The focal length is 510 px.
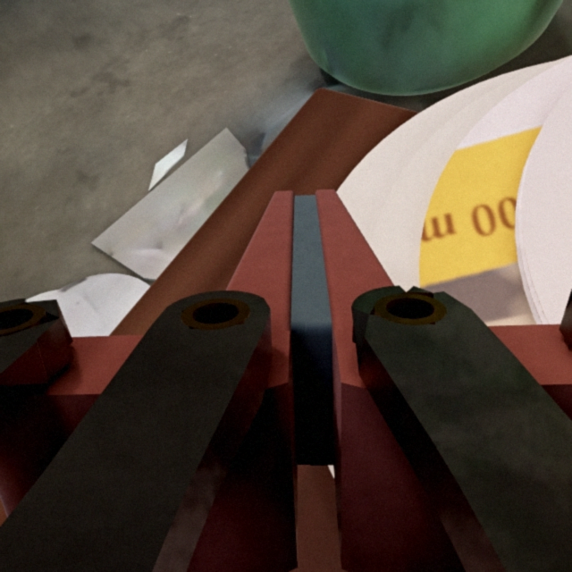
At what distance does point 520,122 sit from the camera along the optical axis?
17.4 cm

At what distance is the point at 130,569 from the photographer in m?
0.022

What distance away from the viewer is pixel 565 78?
7.07 inches

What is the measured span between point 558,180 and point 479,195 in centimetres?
2.2

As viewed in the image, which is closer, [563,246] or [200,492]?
[200,492]

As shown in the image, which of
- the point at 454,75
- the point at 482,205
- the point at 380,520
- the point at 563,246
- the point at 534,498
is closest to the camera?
the point at 534,498

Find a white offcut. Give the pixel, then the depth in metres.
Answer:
[172, 161], 0.682 metres

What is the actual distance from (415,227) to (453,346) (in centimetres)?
13.3

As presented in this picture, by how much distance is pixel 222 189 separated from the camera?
628 millimetres

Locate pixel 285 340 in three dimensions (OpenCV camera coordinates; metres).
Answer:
(0.000, 0.005, 0.049)

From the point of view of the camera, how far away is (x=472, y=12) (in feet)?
1.584

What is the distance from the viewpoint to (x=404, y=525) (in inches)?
1.84

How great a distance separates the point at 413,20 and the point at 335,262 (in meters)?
0.508

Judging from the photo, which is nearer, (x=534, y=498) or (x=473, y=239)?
(x=534, y=498)

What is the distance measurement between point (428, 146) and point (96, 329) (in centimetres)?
46.8

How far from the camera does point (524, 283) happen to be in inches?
5.54

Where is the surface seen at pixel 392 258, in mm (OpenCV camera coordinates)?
(34, -9, 161)

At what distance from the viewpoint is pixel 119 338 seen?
0.051 meters
